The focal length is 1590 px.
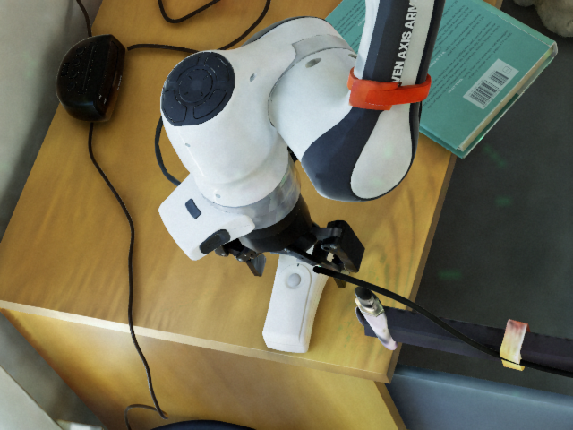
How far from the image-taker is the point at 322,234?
151.2 centimetres

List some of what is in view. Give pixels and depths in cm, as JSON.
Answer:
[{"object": "black power cord", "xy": [131, 295], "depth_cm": 168.1}]

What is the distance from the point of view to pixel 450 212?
190.9cm

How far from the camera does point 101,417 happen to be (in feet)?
6.702

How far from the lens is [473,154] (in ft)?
6.369

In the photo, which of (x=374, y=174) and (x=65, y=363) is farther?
(x=65, y=363)

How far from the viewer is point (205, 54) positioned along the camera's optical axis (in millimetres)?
1340

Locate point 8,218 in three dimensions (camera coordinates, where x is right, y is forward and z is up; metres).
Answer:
(-0.320, 1.828, -0.004)

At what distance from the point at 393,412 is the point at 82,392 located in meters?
0.456

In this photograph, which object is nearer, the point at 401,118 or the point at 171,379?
the point at 401,118

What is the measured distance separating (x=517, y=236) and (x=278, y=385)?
356mm

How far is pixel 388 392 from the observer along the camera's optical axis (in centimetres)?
167.4

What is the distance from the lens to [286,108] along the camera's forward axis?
4.415ft

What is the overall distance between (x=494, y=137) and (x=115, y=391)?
55.6cm

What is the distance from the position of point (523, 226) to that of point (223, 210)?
1.735ft

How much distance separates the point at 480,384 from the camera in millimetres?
1622

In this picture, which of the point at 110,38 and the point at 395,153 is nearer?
the point at 395,153

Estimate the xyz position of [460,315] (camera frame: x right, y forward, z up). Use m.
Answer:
(0.202, 1.839, -0.117)
